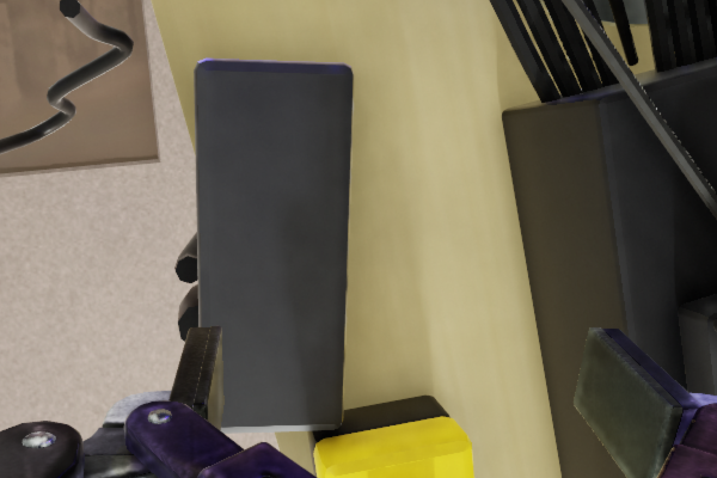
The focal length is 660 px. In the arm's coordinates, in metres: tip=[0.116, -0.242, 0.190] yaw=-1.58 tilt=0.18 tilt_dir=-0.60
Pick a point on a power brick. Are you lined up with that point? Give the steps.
Power brick: pixel (275, 163)
Going straight down, the gripper lands at: (321, 267)
Offset right in the picture ≈ -0.020 m
Offset up in the picture ≈ 0.043 m
Picture right, in the arm's axes = (cos(yaw), sin(yaw)) = (cos(-1.58), sin(-1.58)) = (-0.009, -1.000)
Picture up, in the arm's axes = (-sin(yaw), cos(yaw)) = (1.000, -0.009)
Move = offset right * picture right + offset up * picture up = -0.020 * (-0.009, -1.000) + 0.043 * (1.000, -0.009) = (0.043, 0.020) m
Target = tip + move = (0.116, -0.242) + (0.043, 0.020) = (0.159, -0.222) m
Length of the move = sqrt(0.043^2 + 0.020^2) = 0.047 m
Lined up (within 0.02 m)? 0.047 >= 0.02, so no
